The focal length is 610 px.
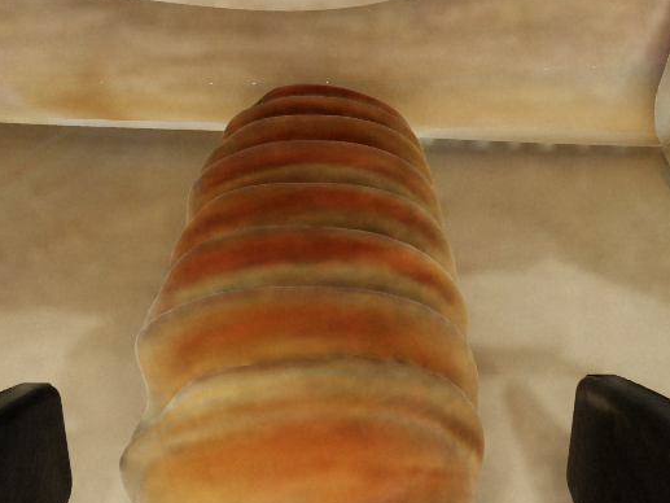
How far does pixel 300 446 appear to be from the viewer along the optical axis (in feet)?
0.273

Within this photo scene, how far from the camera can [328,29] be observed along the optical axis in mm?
206

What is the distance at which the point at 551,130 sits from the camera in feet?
0.765

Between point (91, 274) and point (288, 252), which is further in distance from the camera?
point (91, 274)

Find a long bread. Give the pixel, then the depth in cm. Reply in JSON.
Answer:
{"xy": [320, 491], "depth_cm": 8.2}

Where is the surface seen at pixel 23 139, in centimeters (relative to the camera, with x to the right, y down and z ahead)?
(-12.7, -4.6, 24.7)

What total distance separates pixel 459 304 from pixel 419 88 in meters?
0.115

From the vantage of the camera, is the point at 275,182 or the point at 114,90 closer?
the point at 275,182

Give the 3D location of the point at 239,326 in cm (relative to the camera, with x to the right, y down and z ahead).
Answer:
(-1.5, 1.2, 9.3)

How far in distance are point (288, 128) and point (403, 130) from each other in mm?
36

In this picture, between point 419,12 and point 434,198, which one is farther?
point 419,12

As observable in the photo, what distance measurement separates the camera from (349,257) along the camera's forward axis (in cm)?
10.7

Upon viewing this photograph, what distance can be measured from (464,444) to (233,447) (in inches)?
1.44

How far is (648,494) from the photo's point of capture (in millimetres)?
79

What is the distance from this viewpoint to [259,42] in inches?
8.13

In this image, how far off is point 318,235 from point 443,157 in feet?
0.473

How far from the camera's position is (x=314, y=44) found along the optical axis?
0.206 m

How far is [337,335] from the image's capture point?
94mm
